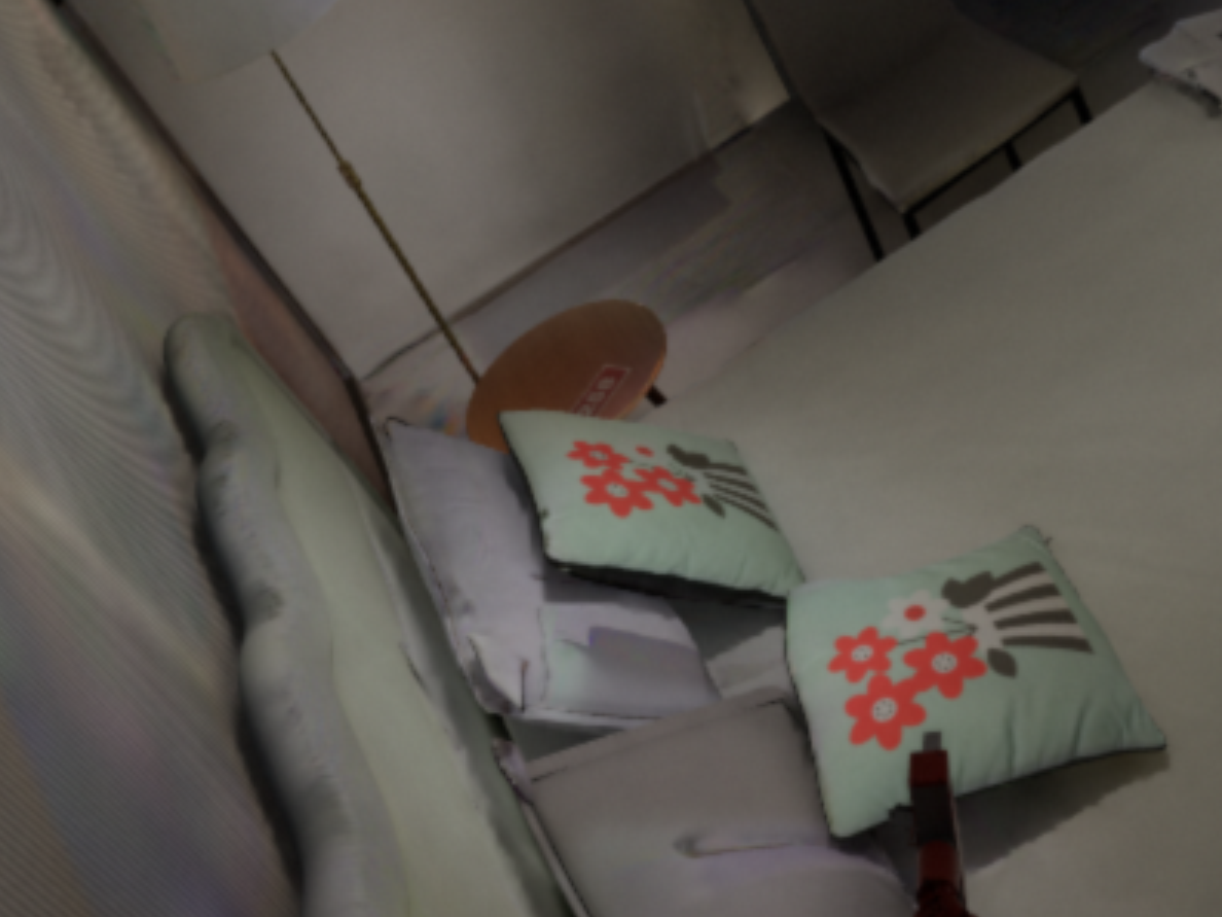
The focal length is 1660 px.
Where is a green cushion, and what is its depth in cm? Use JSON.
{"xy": [918, 643], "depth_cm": 209.3}
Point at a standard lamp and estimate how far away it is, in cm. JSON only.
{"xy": [202, 16], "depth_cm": 305.9}
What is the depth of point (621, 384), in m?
3.228
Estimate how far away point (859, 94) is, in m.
3.487
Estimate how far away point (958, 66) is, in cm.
340.6
